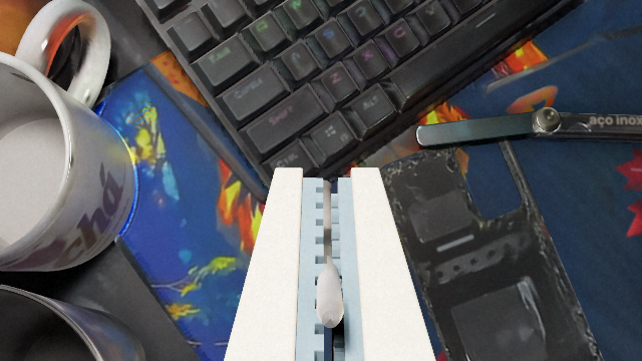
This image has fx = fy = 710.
<question>In three-dimensional space, how far apart are point (403, 277) and point (331, 15)? No need to be exact.</question>
<answer>~11 inches.</answer>
<question>Which has the larger depth value, point (378, 215) or point (331, 15)?</question>
<answer>Point (331, 15).</answer>
<question>Give me the range from the camera to point (565, 80). No need to be exact.</question>
<answer>~15 inches.</answer>
<question>Quick one: point (198, 109) or point (403, 277), which is farther out from the camera?</question>
<answer>Point (198, 109).</answer>
<question>Depth of point (90, 59) from the viewer? No need to be exact.</question>
<answer>~13 inches.</answer>
<question>In three-dimensional space, how far apart are point (90, 59) and point (198, 109)? No need to be exact.</question>
<answer>~2 inches.</answer>
<question>Between point (565, 80) and point (378, 215), how far is it? No need to be exact.</question>
<answer>~12 inches.</answer>
<question>Tell me the distance from the viewpoint to point (31, 182). No need to be exact.</question>
<answer>~14 inches.</answer>
